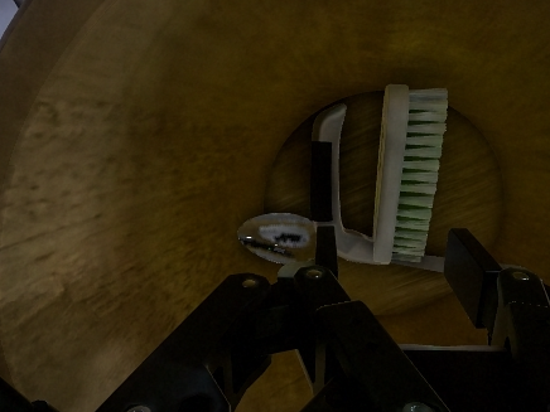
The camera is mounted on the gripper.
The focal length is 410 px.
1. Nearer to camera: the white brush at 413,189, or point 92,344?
Point 92,344.
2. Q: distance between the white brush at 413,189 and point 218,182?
~10.3 centimeters.
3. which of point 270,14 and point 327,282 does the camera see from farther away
Point 270,14.
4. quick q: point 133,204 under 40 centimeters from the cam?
Yes.
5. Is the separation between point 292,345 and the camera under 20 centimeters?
Yes.
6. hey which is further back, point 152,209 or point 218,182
Point 218,182.
